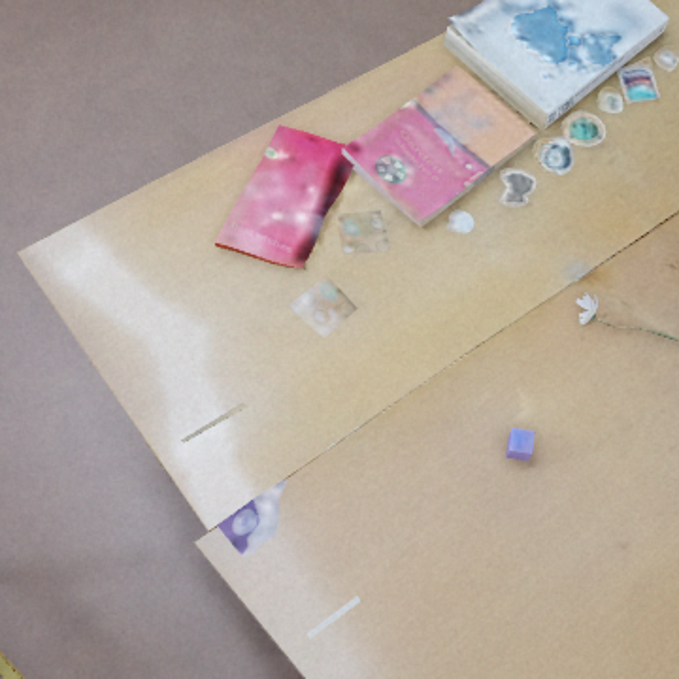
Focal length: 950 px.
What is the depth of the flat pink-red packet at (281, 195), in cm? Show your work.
Real size ≈ 11.6 cm
Opposite edges: (249, 180), (324, 216)
Apparent size = √((324 − 249)² + (216 − 180)²) = 83 px
Depth = focal length × real size ÷ apparent size = 950 × 11.6 ÷ 83 = 132.8 cm
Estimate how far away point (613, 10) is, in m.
1.44
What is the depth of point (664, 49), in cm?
145.6
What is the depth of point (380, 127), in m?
1.32
